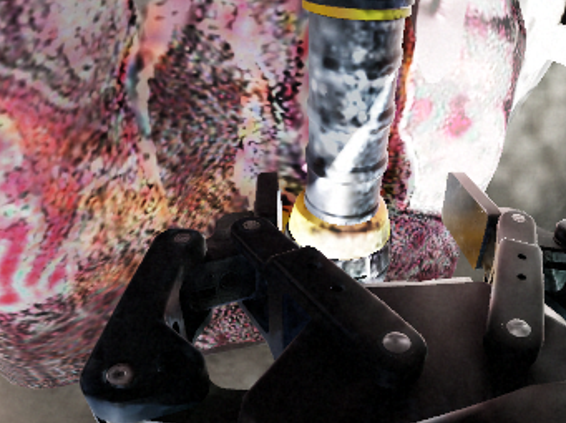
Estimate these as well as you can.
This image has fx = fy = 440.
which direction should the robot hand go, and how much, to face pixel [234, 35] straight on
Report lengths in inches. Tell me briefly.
Translate 2.1 inches left and 2.1 inches up.
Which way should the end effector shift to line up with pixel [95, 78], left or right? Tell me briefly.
I'm going with left.
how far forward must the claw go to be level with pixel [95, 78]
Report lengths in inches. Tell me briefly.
That'd be 1.0 inches.
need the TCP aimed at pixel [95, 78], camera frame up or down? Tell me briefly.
Move up in the image.
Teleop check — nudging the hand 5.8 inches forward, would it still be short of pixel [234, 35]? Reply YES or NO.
NO
